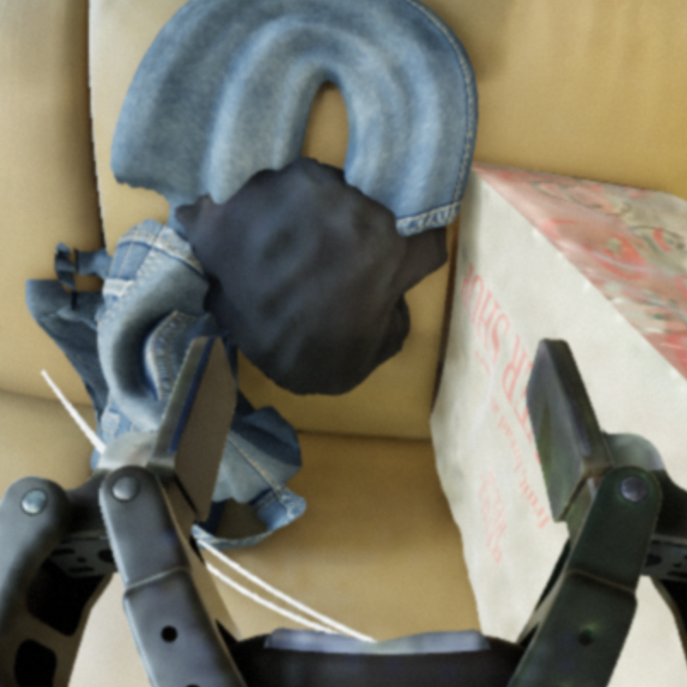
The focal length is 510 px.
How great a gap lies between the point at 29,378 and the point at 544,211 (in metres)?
0.573

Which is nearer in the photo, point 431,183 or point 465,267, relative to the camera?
point 431,183

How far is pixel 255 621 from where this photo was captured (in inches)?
14.28

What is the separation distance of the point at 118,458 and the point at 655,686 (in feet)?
0.701

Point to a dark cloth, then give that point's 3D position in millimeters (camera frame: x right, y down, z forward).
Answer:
(272,281), at (-48, -41, 337)

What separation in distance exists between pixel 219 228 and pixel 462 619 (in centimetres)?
35.7

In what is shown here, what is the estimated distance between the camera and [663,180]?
0.364 m

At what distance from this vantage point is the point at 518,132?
1.139ft

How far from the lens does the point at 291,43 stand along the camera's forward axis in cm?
28.9

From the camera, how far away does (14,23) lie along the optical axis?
31.4 cm

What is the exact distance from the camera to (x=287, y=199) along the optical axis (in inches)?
12.80

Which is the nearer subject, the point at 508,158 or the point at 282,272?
the point at 282,272

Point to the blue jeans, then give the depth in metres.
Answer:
[182,137], 0.320 metres

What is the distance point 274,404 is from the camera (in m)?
0.527

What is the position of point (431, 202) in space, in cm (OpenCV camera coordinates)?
(5.9, -9.5, 32.8)

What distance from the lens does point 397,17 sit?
0.280m

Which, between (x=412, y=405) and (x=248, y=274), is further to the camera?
(x=412, y=405)

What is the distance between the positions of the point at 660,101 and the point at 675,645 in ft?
1.289

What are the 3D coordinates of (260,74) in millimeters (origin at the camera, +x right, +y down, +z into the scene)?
(-57, -172, 292)
